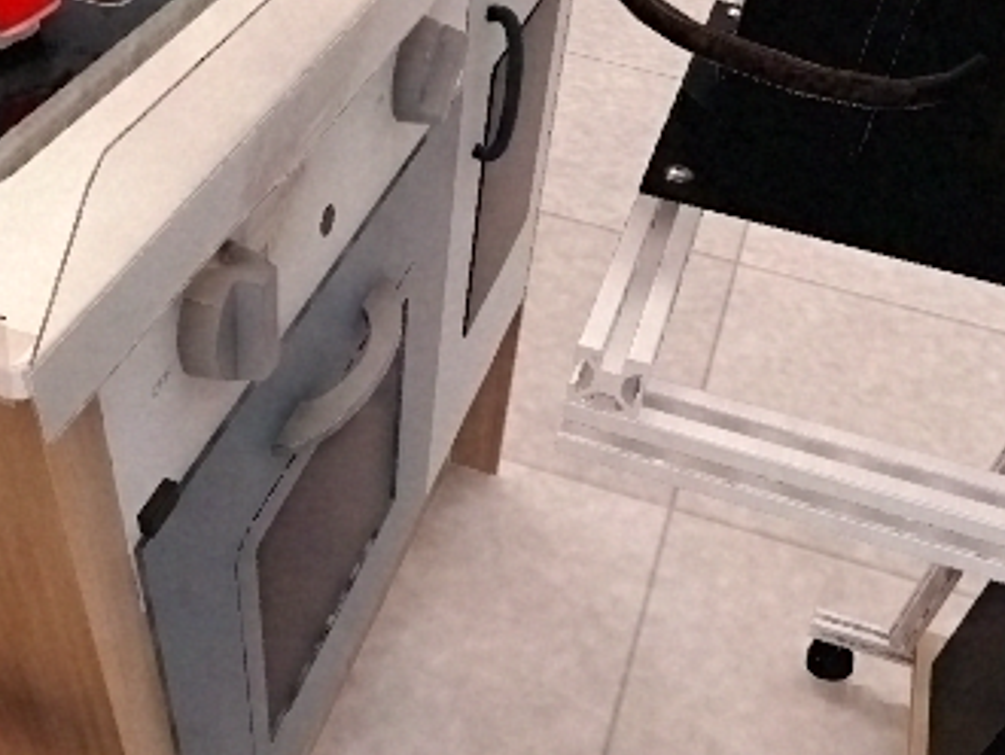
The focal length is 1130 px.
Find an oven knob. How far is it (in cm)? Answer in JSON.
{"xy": [421, 98], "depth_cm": 47.7}
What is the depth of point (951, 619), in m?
1.103
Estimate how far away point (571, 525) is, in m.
1.141
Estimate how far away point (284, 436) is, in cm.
45.1
